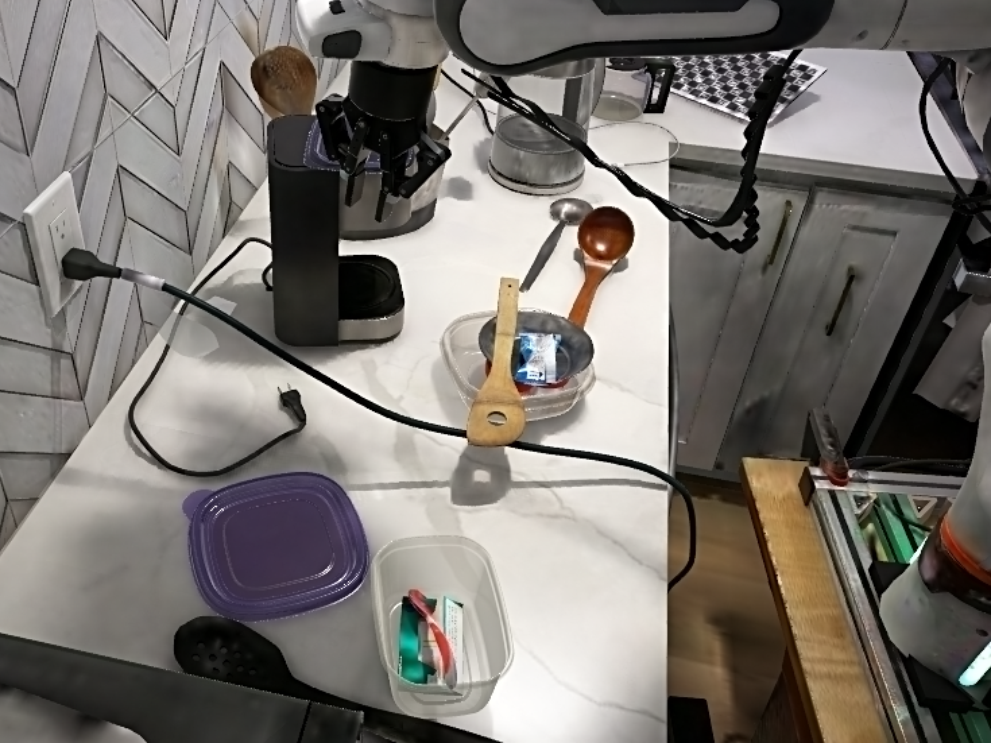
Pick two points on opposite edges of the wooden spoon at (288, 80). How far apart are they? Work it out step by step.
True span ≈ 8.5 cm
Edge pixels: (250, 80), (316, 80)
Span in pixels = 316 − 250 = 66 px
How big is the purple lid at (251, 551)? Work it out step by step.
True span ≈ 17.2 cm
Edge pixels: (190, 564), (363, 529)
Span in pixels = √((363 − 190)² + (564 − 529)²) = 177 px
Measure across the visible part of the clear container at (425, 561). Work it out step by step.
True span ≈ 15.5 cm
Edge pixels: (427, 535), (457, 715)
Span in pixels = √((457 − 427)² + (715 − 535)²) = 182 px
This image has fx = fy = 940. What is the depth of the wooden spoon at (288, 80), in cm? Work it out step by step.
Depth = focal length × true span ÷ span in pixels = 940 × 8.5 ÷ 66 = 121.1 cm
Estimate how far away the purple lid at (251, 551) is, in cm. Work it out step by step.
Depth = focal length × true span ÷ span in pixels = 940 × 17.2 ÷ 177 = 91.3 cm
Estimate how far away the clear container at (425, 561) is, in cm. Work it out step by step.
Depth = focal length × true span ÷ span in pixels = 940 × 15.5 ÷ 182 = 80.1 cm
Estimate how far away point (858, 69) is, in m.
1.954
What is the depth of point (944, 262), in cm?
169.2
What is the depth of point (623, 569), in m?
0.928
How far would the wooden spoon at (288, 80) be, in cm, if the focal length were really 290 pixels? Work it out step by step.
Depth = focal length × true span ÷ span in pixels = 290 × 8.5 ÷ 66 = 37.3 cm
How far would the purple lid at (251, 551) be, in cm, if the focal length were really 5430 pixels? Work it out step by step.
Depth = focal length × true span ÷ span in pixels = 5430 × 17.2 ÷ 177 = 527.7 cm
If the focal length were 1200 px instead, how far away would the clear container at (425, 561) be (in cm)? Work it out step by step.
Depth = focal length × true span ÷ span in pixels = 1200 × 15.5 ÷ 182 = 102.2 cm
